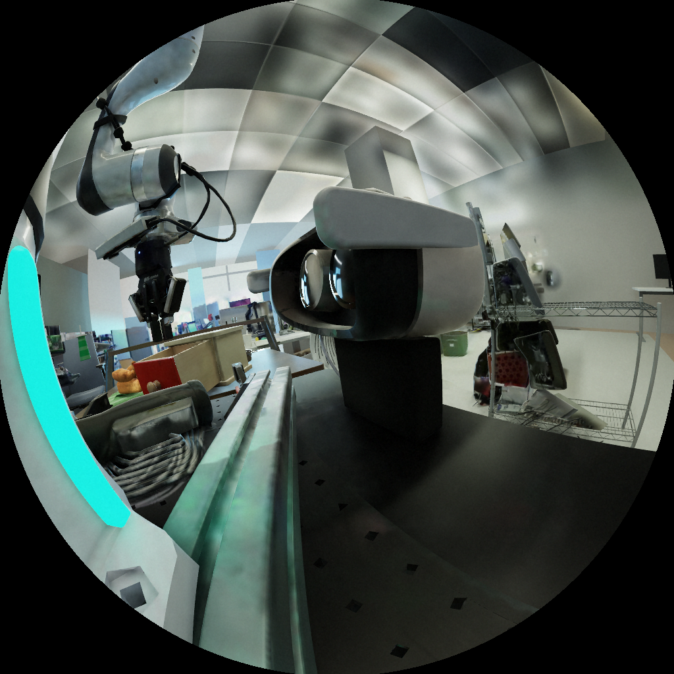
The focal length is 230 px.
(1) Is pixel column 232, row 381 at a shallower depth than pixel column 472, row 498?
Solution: no
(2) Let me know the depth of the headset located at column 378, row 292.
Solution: 94 millimeters
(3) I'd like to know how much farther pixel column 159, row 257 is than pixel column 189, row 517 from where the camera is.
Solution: 249 millimeters
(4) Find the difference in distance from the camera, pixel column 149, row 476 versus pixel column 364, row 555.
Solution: 40 millimeters
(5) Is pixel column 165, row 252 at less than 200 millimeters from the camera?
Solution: no
